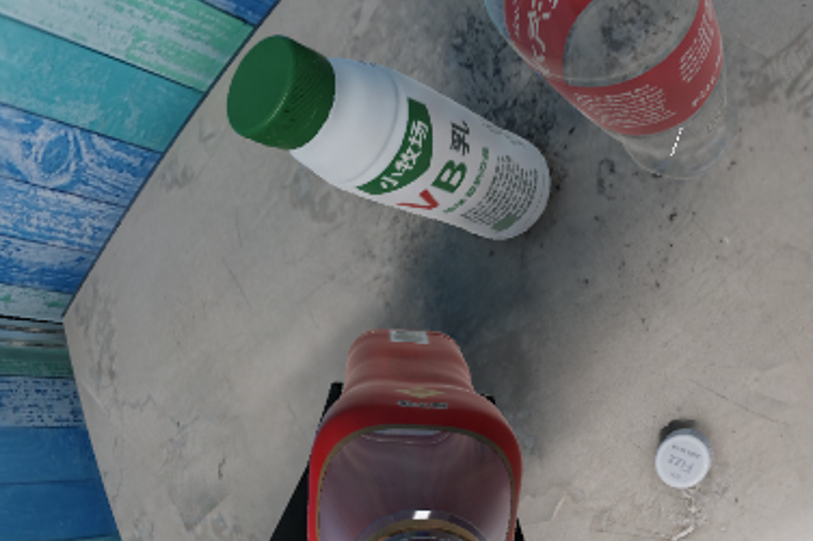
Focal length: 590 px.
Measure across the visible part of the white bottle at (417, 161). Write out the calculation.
Real span ≈ 5.4 cm
Opposite edges: (400, 207), (442, 95)
Span in pixels = √((442 - 400)² + (207 - 95)²) = 120 px
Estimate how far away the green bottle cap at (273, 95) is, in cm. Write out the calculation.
Real span ≈ 3.8 cm
Opposite edges: (251, 140), (299, 43)
Span in pixels = √((299 - 251)² + (140 - 43)²) = 108 px
Distance from the camera = focal length × real span / span in pixels = 590 × 3.8 / 108 = 20.8 cm
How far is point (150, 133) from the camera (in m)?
0.618
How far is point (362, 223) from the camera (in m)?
0.431
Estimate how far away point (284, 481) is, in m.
0.436
